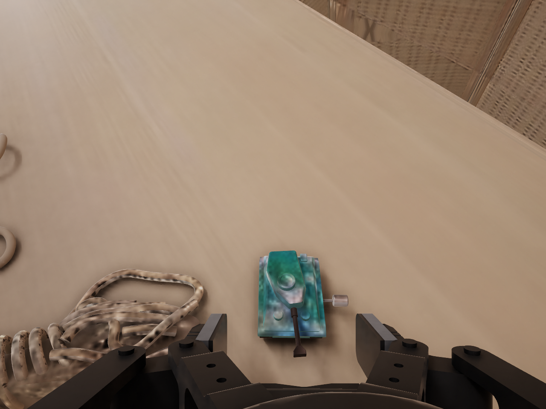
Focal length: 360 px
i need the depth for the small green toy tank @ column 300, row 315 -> Roughly 184mm.
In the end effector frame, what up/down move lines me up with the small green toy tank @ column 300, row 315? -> Up: 4mm.
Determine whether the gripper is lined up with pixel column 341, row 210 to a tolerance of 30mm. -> No.
